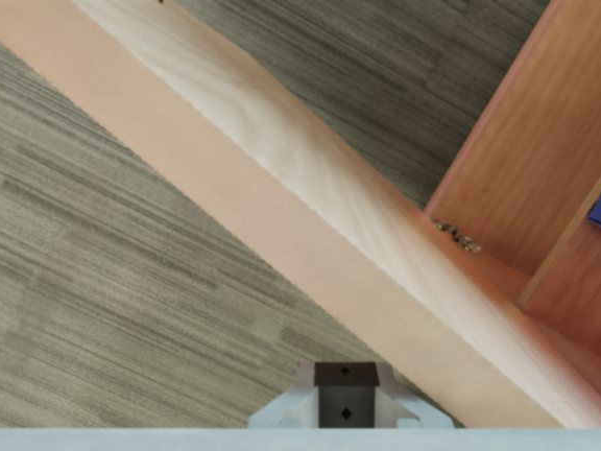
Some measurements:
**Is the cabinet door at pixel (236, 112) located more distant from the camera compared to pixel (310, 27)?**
no

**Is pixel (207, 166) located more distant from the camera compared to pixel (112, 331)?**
no

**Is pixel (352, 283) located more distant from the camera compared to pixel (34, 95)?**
no

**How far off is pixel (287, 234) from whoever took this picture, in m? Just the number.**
0.127

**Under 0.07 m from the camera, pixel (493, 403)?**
no

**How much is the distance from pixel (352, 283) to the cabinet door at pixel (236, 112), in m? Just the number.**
0.070

